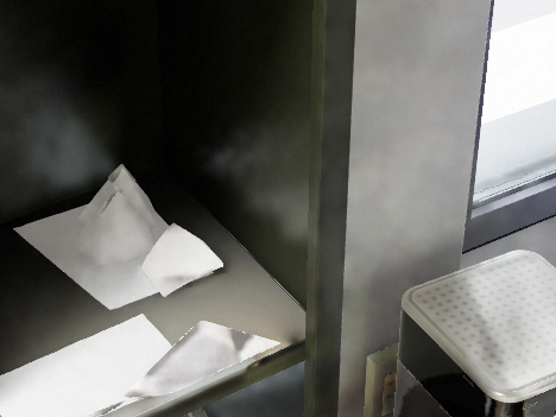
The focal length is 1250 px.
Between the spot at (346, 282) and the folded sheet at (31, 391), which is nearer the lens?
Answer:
the folded sheet at (31, 391)
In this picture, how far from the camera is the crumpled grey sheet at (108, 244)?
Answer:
roughly 114.9 centimeters
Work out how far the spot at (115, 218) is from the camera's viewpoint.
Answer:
roughly 114.8 centimeters
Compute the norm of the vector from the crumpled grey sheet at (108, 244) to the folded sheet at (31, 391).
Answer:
roughly 17.7 centimeters
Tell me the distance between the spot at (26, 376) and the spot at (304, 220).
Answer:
roughly 26.6 centimeters
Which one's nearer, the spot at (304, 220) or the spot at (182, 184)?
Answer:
the spot at (304, 220)
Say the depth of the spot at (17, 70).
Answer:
roughly 112.2 centimeters
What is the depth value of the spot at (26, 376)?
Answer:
roughly 104.0 centimeters
